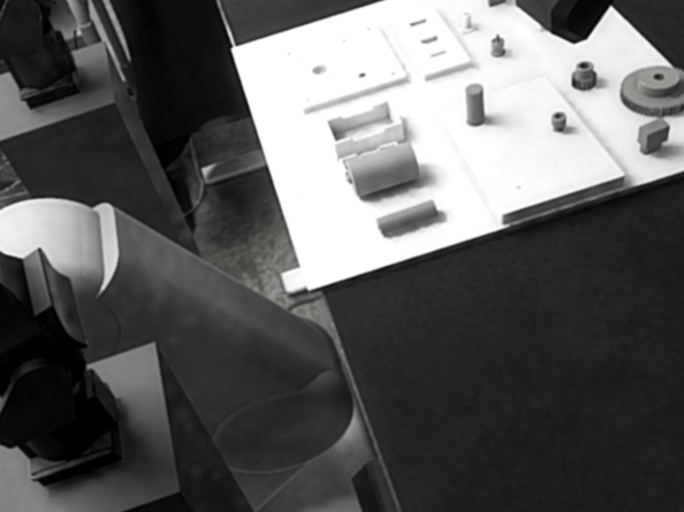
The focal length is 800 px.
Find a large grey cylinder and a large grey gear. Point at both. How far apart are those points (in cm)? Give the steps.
Large grey cylinder: at (378, 177), depth ≈ 68.6 cm
Large grey gear: at (656, 82), depth ≈ 69.7 cm
Gap in the image plane ≈ 25.9 cm
Depth gap = 69.7 - 68.6 = 1.1 cm
Straight-line distance = √(gap in the image plane² + depth gap²) = √(25.9² + 1.1²) = 25.9 cm
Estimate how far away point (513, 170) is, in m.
0.671
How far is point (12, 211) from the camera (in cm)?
77.1
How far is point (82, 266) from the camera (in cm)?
73.4
